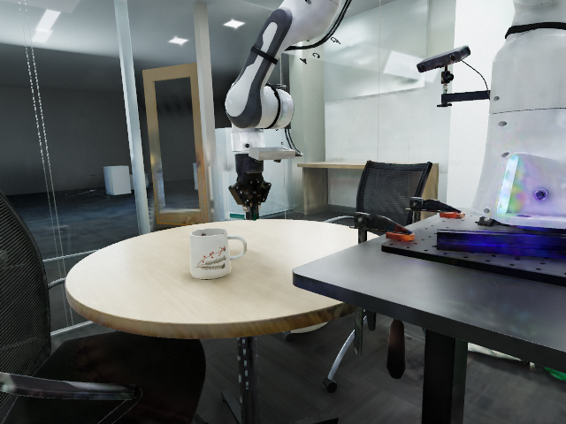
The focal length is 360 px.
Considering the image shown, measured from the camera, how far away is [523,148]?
0.455 m

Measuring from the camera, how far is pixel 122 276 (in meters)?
0.889

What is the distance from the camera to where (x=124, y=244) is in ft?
3.944

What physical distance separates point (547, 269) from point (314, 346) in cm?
161.8

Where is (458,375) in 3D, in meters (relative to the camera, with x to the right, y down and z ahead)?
(0.296, 0.276, 0.608)

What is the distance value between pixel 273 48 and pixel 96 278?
67.8 cm

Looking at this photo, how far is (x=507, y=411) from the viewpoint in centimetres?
139.3

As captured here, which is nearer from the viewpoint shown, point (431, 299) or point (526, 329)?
point (526, 329)

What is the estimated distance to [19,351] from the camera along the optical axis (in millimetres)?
946

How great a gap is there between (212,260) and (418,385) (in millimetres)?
1216

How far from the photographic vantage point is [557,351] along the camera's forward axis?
26.7cm

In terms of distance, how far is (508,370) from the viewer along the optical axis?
163.7cm

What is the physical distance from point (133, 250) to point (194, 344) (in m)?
0.344

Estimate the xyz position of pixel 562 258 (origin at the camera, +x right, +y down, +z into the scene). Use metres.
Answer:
(0.337, 0.056, 0.435)

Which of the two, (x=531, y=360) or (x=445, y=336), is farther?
(x=445, y=336)

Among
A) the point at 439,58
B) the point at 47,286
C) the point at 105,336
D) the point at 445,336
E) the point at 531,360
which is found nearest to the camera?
the point at 531,360

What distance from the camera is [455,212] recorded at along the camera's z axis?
69.2cm
